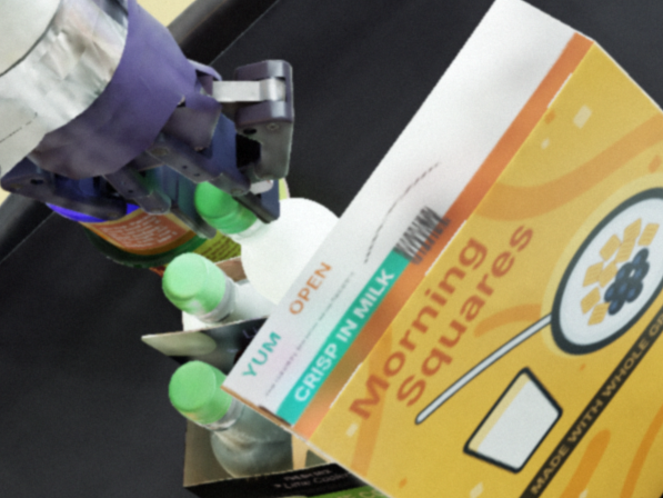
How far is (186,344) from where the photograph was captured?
131.6 cm

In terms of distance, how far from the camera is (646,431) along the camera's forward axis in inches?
51.59

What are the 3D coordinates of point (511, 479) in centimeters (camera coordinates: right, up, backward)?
(7.8, -10.0, -124.3)

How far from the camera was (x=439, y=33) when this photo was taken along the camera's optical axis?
4.929 feet

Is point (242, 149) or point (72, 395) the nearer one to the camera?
point (242, 149)

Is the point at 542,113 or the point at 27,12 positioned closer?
the point at 27,12

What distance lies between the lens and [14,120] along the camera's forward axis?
1.058m

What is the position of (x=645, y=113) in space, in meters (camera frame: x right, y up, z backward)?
(0.127, 0.055, -1.166)

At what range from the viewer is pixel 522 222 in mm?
1142

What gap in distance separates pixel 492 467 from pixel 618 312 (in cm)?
8.5

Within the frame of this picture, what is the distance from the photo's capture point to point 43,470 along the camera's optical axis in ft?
4.979

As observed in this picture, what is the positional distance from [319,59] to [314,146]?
5.0 centimetres

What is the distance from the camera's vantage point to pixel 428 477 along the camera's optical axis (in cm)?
119.2

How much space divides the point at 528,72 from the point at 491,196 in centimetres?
5.1

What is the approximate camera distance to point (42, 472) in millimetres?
1517

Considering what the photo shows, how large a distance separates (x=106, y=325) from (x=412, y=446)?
39.5 centimetres

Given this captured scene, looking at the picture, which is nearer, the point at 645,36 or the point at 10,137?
the point at 10,137
